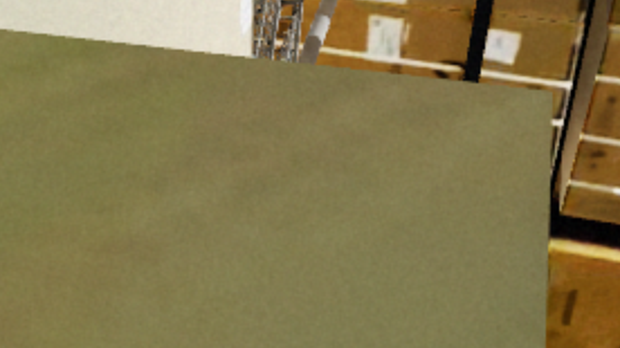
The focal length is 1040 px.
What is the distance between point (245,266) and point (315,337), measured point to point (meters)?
Somewhere around 0.017 m.

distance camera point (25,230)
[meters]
Looks like 0.154 m.

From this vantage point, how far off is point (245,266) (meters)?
Its depth is about 0.149 m.

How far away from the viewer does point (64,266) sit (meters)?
Somewhere near 0.149 m.

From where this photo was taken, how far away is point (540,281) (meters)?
About 0.149 m.

